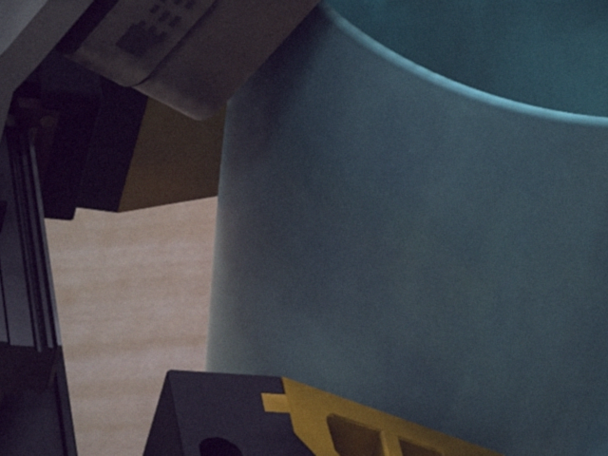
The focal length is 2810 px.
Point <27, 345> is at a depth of 375 mm.
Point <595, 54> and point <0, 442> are 128 mm apart.
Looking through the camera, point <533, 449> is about 417 mm away.
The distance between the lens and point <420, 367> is 404 mm.
